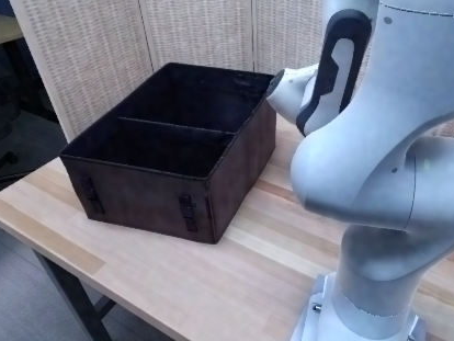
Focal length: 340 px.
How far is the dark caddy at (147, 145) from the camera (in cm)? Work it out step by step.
True span ≈ 45.4 cm
Edges: (76, 135), (267, 163)
Apparent span = √((267 − 76)² + (163 − 135)²) = 193 px
Depth = focal length × true span ÷ apparent span = 340 × 45.4 ÷ 193 = 80.0 cm
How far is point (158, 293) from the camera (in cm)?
63.9
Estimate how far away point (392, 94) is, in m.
0.299
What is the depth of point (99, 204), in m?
0.733
